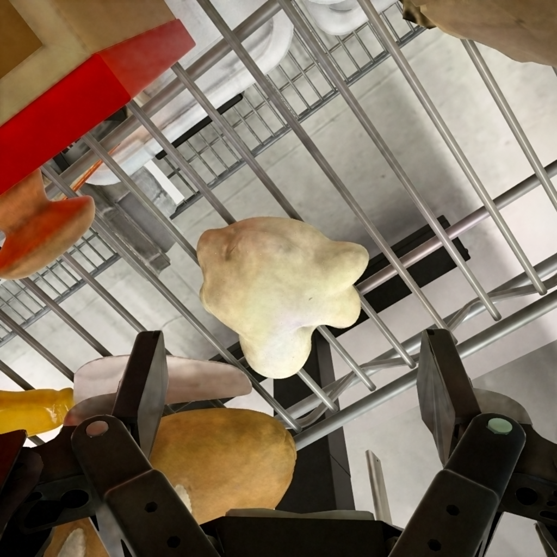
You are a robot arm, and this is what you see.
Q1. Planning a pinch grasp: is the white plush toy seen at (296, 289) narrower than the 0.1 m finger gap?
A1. Yes.

